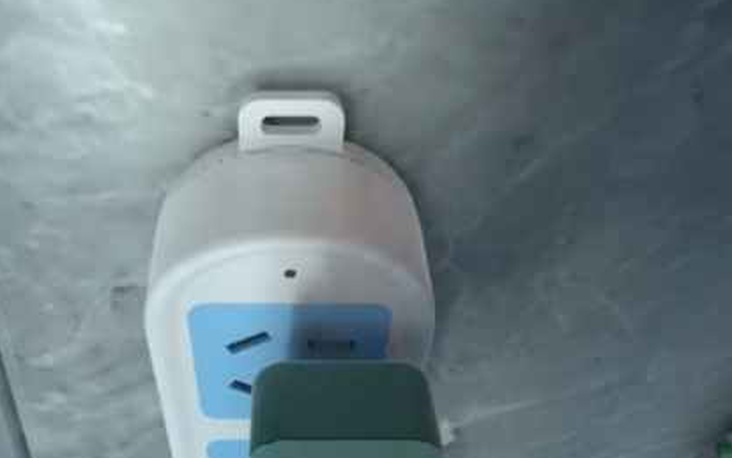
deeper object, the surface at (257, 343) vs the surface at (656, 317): The surface at (656, 317).
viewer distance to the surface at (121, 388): 16.4cm.
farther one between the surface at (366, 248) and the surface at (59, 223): The surface at (59, 223).
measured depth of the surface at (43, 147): 11.3cm.
